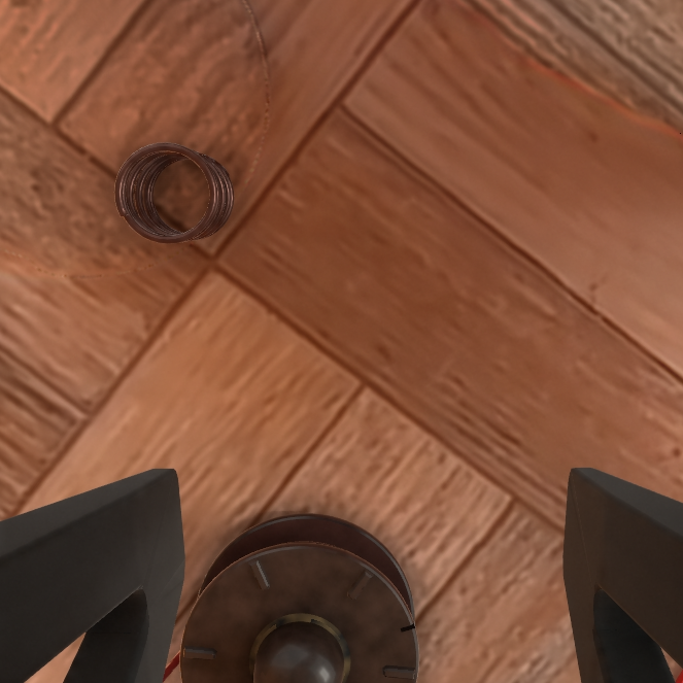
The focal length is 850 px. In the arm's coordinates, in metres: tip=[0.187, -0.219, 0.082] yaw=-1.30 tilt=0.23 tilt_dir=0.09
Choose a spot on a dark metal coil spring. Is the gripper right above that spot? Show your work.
Dark metal coil spring: pixel (210, 225)
Spot straight below the gripper: (365, 354)
Offset right in the image ≈ -0.036 m
Offset up in the image ≈ 0.033 m
Image right, in the arm's axes = (cos(yaw), sin(yaw)) = (cos(-1.30), sin(-1.30)) = (0.267, -0.964)
Image up, in the arm's axes = (-sin(yaw), cos(yaw)) = (0.964, 0.267)
Move = offset right × image right + offset up × image up = -0.036 × (0.267, -0.964) + 0.033 × (0.964, 0.267) = (0.022, 0.044) m
New position = tip + move = (0.187, -0.219) + (0.022, 0.044) = (0.209, -0.175) m
Distance to move = √(0.022² + 0.044²) = 0.049 m
Lined up (within 0.02 m)? 0.049 ≥ 0.02, so no
